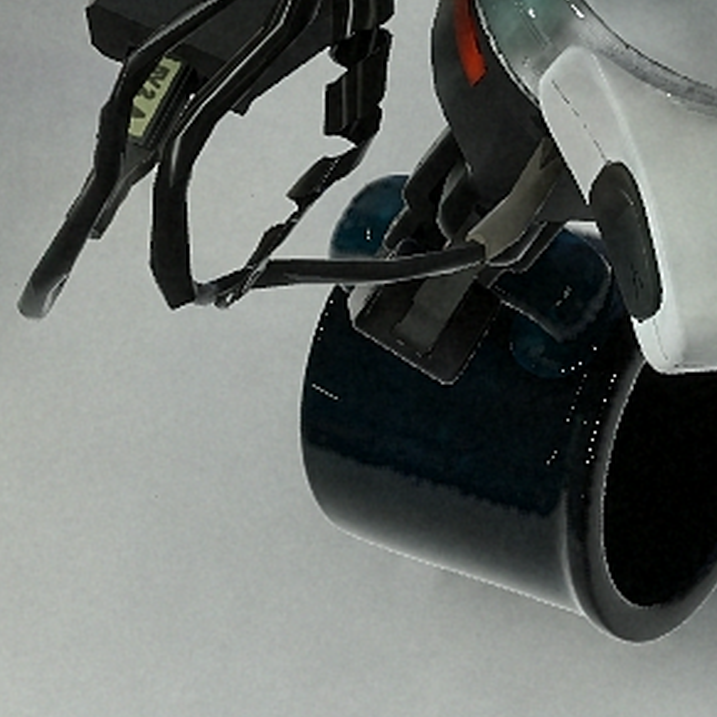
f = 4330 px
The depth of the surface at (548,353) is 1.079 meters.
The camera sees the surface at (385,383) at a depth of 1.106 meters.
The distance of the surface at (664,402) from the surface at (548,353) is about 0.094 meters.
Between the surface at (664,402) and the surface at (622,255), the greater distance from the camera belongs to the surface at (664,402).
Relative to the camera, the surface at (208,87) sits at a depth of 0.766 meters.
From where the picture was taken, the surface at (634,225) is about 0.885 meters away.
